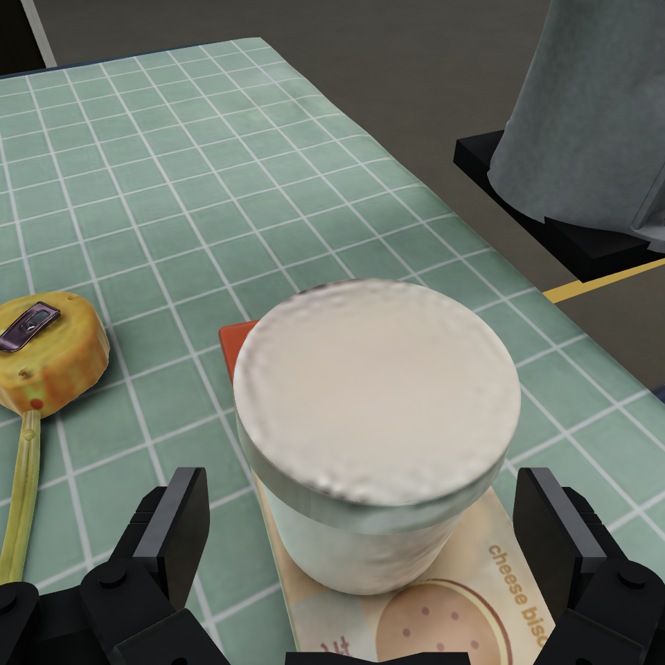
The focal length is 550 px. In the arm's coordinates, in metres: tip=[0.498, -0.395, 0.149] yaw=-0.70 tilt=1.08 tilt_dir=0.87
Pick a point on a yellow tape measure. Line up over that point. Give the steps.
Yellow tape measure: pixel (27, 359)
Spot straight below the gripper: (356, 552)
Gap right in the image ≈ -0.162 m
Gap up in the image ≈ 0.100 m
Image right, in the arm's axes = (cos(yaw), sin(yaw)) = (cos(-0.70), sin(-0.70)) = (0.765, -0.644)
Image up, in the arm's axes = (-sin(yaw), cos(yaw)) = (0.644, 0.765)
Move = gap right × image right + gap up × image up = -0.162 × (0.765, -0.644) + 0.100 × (0.644, 0.765) = (-0.060, 0.181) m
Goal = tip + move = (0.498, -0.395) + (-0.060, 0.181) = (0.438, -0.214) m
Distance to move = √((-0.060)² + 0.181²) = 0.191 m
Lined up before moving (within 0.02 m)? 0.191 ≥ 0.02, so no
